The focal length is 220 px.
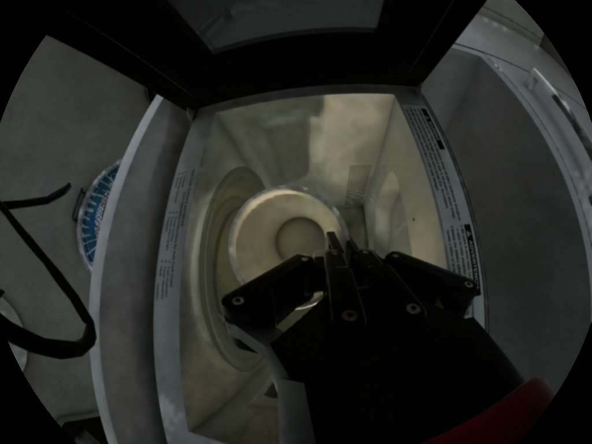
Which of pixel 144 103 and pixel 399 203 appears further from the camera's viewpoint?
pixel 144 103

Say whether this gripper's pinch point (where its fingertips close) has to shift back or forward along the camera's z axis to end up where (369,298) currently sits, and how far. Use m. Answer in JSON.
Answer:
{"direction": "back", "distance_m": 0.083}

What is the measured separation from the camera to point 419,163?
6.08 inches

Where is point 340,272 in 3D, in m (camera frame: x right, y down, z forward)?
(0.020, 0.023, 0.095)

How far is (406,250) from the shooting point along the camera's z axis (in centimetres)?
25.7

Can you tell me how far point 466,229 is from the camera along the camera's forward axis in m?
0.124

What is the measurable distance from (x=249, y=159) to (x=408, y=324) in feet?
0.923

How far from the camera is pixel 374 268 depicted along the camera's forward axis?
0.321 feet

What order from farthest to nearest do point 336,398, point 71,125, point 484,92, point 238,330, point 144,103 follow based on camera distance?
1. point 144,103
2. point 71,125
3. point 484,92
4. point 238,330
5. point 336,398

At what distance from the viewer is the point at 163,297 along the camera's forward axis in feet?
0.464

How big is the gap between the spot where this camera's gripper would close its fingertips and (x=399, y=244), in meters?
0.163

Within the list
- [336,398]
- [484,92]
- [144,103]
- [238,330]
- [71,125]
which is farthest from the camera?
[144,103]

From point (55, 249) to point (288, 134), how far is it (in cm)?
65.2

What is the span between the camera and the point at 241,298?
83mm

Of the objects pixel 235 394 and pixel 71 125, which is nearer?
pixel 235 394

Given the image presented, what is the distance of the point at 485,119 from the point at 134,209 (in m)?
0.403

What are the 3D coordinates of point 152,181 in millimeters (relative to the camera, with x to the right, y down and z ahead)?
(-136, -38, 171)

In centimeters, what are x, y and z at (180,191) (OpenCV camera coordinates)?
(-10.5, -2.8, 17.3)

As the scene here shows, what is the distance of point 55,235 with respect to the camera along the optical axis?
30.7 cm

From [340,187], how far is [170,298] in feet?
1.033

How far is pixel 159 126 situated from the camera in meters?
0.174

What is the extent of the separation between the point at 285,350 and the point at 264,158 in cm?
27.5

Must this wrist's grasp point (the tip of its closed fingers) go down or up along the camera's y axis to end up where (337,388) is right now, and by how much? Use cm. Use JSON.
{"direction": "down", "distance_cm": 1.6}

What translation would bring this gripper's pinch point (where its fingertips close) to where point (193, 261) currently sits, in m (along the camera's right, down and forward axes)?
(-0.122, 0.018, 0.003)

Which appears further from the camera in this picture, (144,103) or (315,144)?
(144,103)

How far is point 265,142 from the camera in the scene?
274 mm

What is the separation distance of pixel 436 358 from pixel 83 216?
2.405 feet
